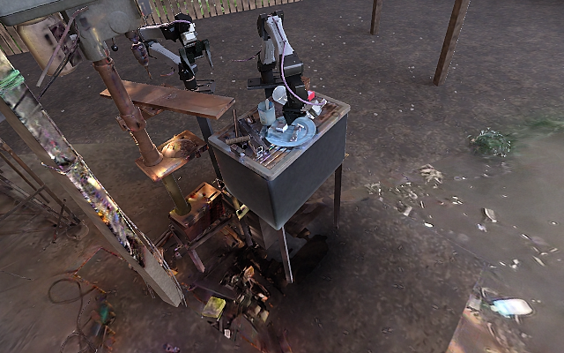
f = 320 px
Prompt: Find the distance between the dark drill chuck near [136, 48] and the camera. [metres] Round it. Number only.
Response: 1.2

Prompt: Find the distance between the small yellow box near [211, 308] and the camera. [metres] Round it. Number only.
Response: 1.8

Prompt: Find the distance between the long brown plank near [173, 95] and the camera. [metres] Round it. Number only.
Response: 1.3

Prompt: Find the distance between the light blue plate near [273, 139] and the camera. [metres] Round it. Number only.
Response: 1.3

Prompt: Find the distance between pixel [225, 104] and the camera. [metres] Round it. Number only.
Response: 1.2

